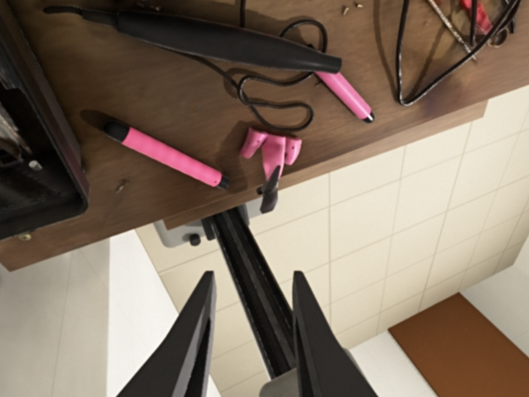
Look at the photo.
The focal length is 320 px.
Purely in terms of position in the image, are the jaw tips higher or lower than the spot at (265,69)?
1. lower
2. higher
1. lower
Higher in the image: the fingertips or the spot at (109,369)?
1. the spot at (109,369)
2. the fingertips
2. the fingertips
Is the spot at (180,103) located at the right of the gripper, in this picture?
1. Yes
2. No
2. No
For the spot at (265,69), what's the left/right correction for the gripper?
6 mm right
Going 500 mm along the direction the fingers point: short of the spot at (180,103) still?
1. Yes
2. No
2. No
